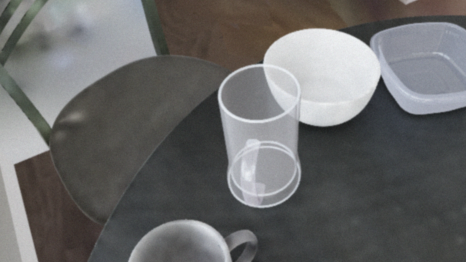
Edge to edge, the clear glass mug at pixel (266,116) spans 8.1 cm.
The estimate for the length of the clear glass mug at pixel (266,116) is 15.9 cm.
